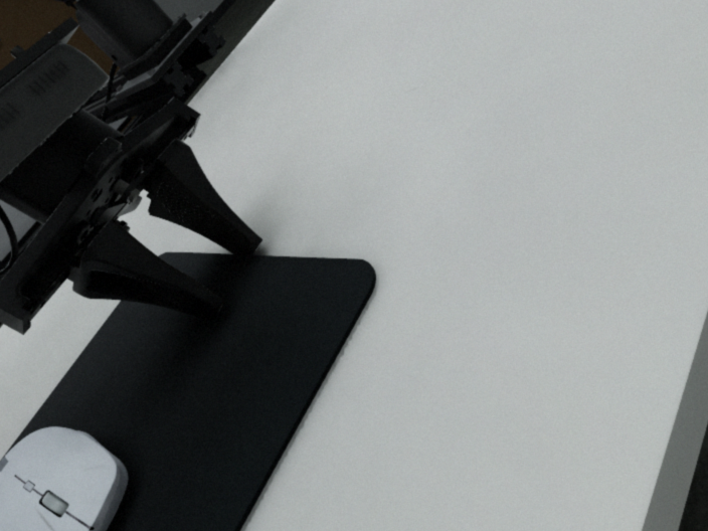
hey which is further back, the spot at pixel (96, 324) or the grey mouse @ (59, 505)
I think the spot at pixel (96, 324).
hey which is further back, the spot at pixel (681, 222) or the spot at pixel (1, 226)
I think the spot at pixel (1, 226).
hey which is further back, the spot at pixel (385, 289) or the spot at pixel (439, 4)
I think the spot at pixel (439, 4).
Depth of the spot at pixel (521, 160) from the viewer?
Depth: 0.254 metres.
